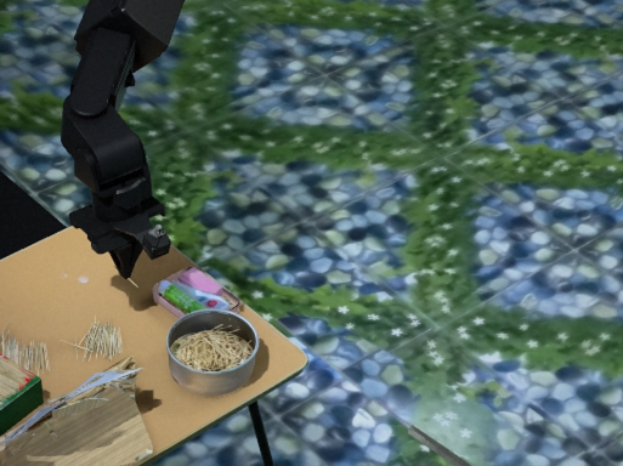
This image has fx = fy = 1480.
- the grey metal pot at pixel [216, 318] broader than 4 cm
Yes or no?
- yes
